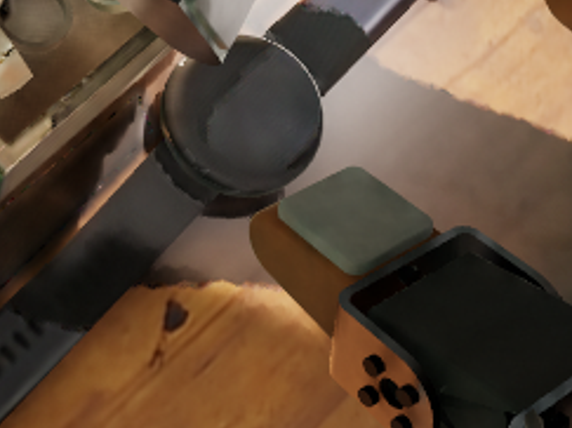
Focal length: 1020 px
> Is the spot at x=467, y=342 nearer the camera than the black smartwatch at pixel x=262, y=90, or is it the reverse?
The spot at x=467, y=342, by the look of it.
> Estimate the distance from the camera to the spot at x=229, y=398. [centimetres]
27.2 cm from the camera.
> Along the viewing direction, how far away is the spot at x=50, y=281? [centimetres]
Approximately 26.0 cm.
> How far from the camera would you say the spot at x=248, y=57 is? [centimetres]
Roughly 28.2 cm.
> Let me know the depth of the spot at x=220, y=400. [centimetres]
It's about 27.1 cm away.
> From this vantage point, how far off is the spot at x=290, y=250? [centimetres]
It's about 20.5 cm away.
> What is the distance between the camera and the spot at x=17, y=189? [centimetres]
Close to 26.5 cm.
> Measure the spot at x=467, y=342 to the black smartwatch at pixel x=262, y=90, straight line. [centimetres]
Straight line: 12.1 cm.
